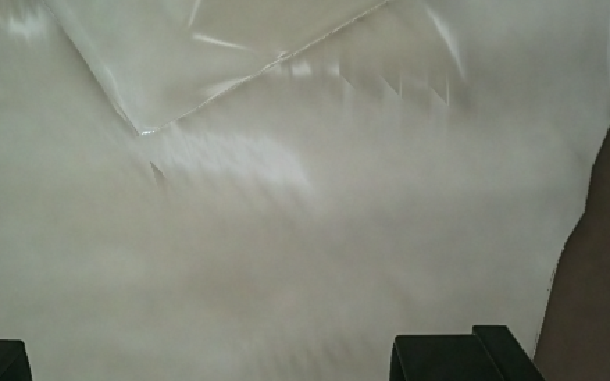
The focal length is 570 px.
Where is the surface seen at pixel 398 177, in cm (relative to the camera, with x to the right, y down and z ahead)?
(3.9, -0.5, 24.3)

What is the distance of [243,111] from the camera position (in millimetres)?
228

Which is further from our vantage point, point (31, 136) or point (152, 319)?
point (152, 319)

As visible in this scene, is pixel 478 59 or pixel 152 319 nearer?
pixel 478 59

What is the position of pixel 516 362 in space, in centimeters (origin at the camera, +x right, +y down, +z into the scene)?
(2.5, 2.0, 6.8)

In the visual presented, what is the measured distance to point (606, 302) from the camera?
27.4cm

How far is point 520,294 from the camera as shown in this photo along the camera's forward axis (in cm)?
26.9

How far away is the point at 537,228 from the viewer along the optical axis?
10.02 inches

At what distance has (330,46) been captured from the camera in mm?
224

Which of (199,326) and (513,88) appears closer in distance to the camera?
(513,88)

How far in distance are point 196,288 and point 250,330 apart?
3.3 cm

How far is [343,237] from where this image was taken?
256mm

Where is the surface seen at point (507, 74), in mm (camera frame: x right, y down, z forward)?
(79, -45, 227)

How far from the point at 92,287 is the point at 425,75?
17.5 cm

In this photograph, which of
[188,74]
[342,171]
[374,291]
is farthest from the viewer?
[374,291]

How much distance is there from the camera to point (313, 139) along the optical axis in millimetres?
235

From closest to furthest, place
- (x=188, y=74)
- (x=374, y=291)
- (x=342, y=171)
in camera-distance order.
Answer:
(x=188, y=74), (x=342, y=171), (x=374, y=291)

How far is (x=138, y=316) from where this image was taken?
0.882ft

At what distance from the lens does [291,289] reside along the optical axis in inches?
10.46

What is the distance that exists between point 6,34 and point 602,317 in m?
0.29

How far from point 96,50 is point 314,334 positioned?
6.23 inches

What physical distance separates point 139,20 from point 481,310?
0.640 ft
